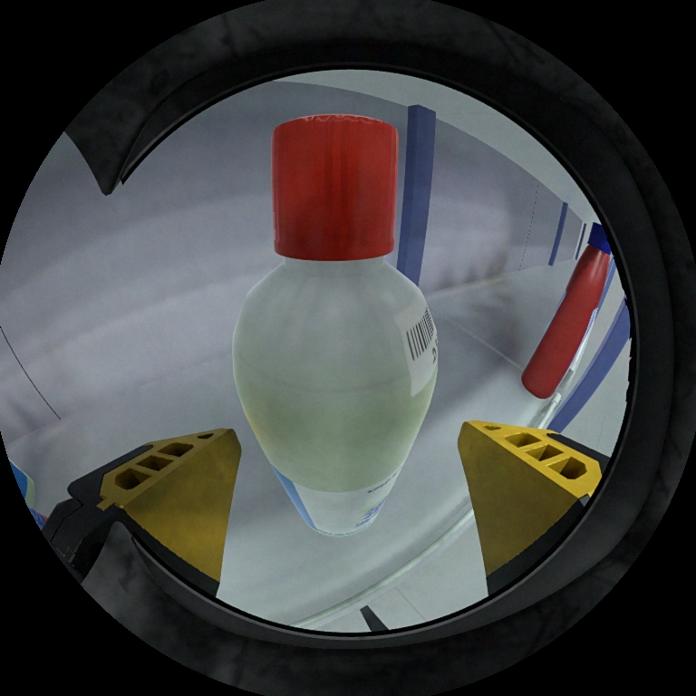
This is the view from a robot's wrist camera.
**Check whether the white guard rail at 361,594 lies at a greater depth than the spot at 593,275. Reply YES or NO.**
NO.

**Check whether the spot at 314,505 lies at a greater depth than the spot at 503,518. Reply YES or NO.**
YES.

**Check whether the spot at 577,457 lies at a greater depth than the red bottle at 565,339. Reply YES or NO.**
NO.

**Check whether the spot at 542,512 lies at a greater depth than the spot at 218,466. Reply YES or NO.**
NO.

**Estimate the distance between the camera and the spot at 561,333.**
7.5 in.

